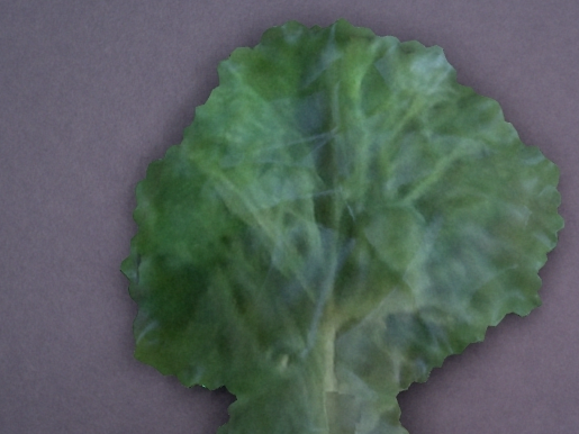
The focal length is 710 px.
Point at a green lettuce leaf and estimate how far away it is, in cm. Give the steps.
Location: (311, 190)
Edge pixels: (145, 177), (446, 356)
Apparent size = √((446 − 145)² + (356 − 177)²) = 350 px
Actual size ≈ 10.1 cm
Depth = focal length × actual size / apparent size = 710 × 10.1 / 350 = 20.5 cm
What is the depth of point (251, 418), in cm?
19.6
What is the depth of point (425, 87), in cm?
20.3
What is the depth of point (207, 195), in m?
0.196
